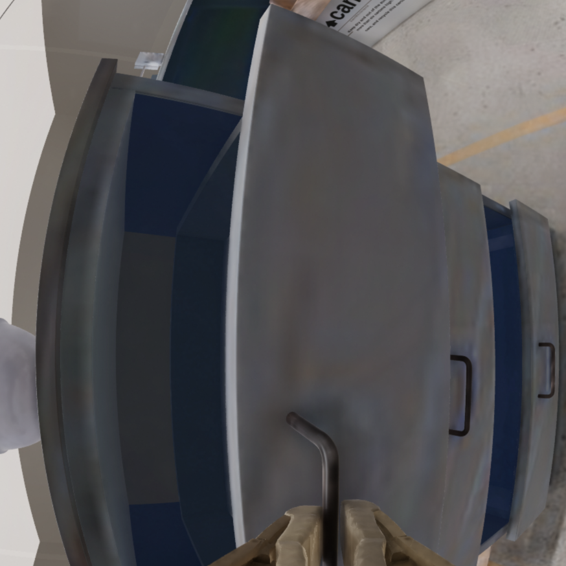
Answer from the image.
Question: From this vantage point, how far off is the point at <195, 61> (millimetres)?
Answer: 983

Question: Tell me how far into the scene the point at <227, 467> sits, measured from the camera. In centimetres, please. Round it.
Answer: 55

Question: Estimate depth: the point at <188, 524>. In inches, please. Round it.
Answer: 19

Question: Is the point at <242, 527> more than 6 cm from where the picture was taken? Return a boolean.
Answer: True

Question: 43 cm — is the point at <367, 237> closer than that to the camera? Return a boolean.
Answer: True

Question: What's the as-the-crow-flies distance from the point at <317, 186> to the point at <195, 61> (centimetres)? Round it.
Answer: 112

